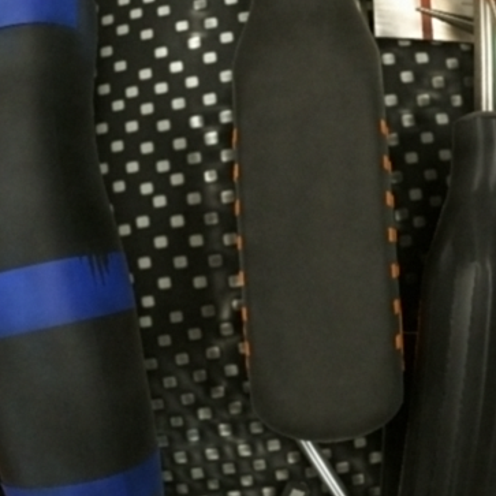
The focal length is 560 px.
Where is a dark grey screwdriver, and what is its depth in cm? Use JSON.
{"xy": [304, 114], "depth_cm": 8.9}
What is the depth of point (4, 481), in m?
0.092
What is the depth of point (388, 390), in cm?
9.3
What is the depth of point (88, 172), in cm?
9.8
